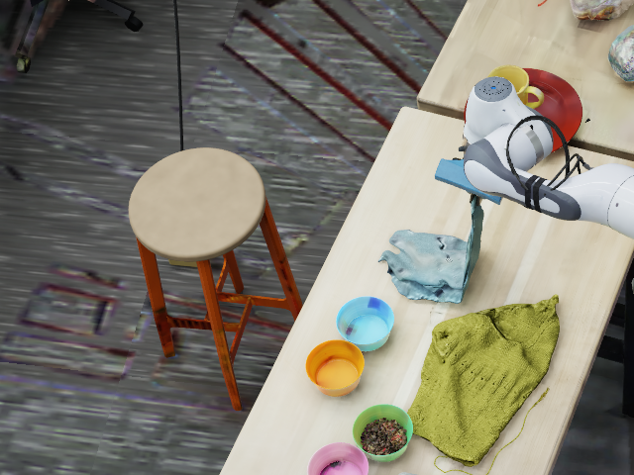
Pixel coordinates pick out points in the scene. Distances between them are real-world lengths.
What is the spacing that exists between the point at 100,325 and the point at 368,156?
0.916m

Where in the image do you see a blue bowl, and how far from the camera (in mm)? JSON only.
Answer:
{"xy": [365, 326], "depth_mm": 3636}

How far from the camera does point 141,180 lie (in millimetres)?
4342

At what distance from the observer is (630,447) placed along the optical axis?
14.669ft

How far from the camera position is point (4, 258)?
5083 mm

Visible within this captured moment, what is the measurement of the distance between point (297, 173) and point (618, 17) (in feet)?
4.391

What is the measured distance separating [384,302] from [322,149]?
1.620 m

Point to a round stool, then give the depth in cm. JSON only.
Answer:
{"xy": [187, 200], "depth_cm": 428.7}

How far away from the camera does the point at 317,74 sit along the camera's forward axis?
5355mm

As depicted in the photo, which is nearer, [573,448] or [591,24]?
[591,24]

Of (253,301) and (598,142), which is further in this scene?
(253,301)

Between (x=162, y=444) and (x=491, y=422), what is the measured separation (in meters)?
1.422

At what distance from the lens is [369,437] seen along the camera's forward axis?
345.3 cm

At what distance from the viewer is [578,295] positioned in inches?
142.81

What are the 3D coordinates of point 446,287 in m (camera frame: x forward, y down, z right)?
(3.661, 0.103, 0.267)

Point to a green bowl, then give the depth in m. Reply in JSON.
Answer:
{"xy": [399, 414], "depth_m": 3.461}

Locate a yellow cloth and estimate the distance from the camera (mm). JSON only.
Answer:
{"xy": [474, 371], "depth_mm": 3531}

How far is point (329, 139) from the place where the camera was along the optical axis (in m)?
5.198

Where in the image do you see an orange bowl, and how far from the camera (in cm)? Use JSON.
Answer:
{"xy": [345, 362], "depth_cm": 358.9}

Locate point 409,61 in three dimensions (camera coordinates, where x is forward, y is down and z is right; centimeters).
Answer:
(534.0, -52.9, 27.9)

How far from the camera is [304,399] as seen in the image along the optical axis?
3.551 m

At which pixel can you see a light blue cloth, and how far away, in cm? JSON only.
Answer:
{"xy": [449, 257], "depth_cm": 369.8}

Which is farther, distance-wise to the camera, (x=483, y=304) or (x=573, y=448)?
(x=573, y=448)
